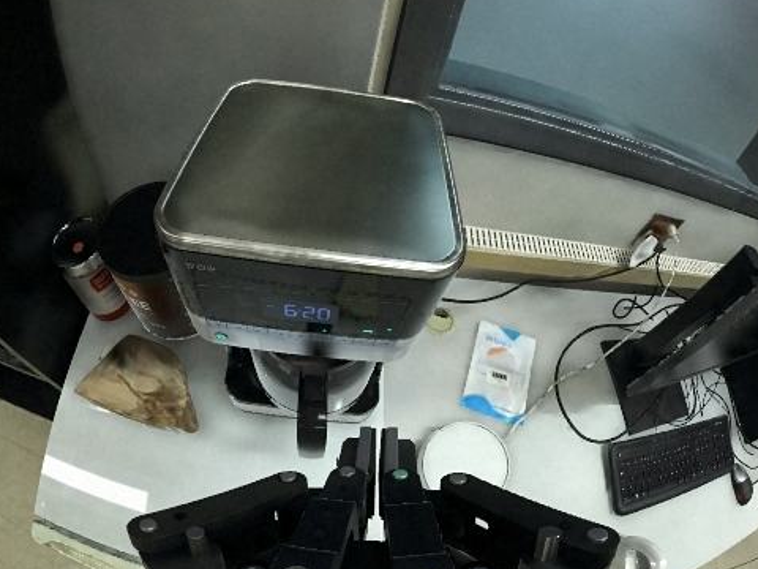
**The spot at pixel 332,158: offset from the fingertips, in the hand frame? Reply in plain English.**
From the current fingertip position, the spot at pixel 332,158 is reached by moving 37 mm to the left, 155 mm up and 109 mm forward.

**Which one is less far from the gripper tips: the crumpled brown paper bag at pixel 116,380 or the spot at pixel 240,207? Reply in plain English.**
Comparing distances from the fingertips to the crumpled brown paper bag and to the spot at pixel 240,207, the shorter one belongs to the spot at pixel 240,207.

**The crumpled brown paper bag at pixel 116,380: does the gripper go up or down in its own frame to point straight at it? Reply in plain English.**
In the gripper's frame, pointing straight at the crumpled brown paper bag at pixel 116,380 requires the gripper to move down.

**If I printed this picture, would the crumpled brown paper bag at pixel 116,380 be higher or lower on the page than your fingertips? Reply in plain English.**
In the picture, the crumpled brown paper bag at pixel 116,380 appears higher than the fingertips.

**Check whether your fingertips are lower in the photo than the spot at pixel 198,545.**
No.

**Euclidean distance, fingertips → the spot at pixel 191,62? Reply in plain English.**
Distance from the claw tips to the spot at pixel 191,62 is estimated at 450 mm.

